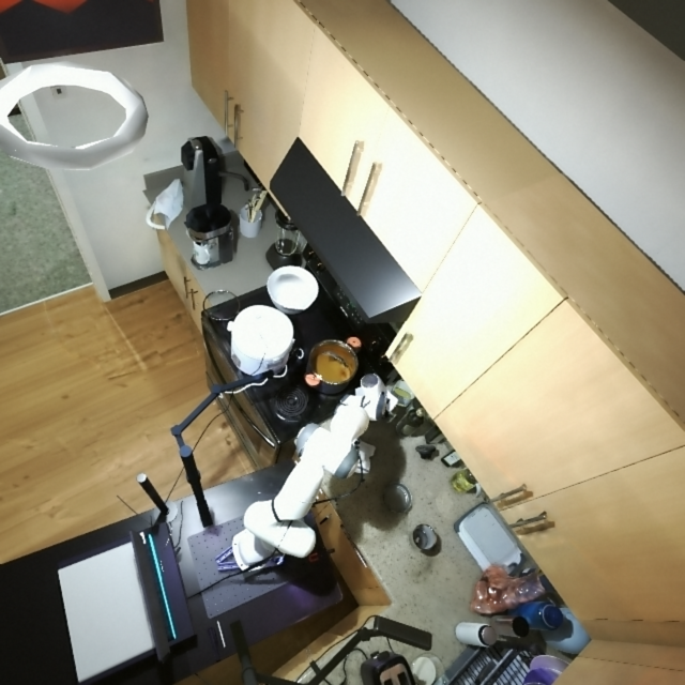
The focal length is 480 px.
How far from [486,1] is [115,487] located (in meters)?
2.795

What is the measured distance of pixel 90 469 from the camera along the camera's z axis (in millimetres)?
2722

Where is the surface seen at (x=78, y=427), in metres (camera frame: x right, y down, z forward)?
(-1.556, 0.502, 2.817)

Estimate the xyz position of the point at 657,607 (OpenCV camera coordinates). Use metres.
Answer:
(0.771, 0.648, 1.169)

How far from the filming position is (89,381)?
9.705 ft

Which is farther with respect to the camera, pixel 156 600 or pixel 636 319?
pixel 156 600

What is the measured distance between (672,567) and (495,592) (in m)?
1.006

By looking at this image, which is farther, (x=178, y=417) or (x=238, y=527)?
(x=178, y=417)

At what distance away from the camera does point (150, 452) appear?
283.3cm

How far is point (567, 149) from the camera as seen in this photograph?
1224 millimetres

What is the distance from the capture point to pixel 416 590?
6.422 feet

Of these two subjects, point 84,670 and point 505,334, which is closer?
point 505,334

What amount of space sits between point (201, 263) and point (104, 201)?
675 millimetres

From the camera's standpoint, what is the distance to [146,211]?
2.798 meters

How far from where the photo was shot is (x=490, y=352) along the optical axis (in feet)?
4.239

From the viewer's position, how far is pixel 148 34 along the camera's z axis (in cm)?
199.8

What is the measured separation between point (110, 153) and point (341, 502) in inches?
70.64
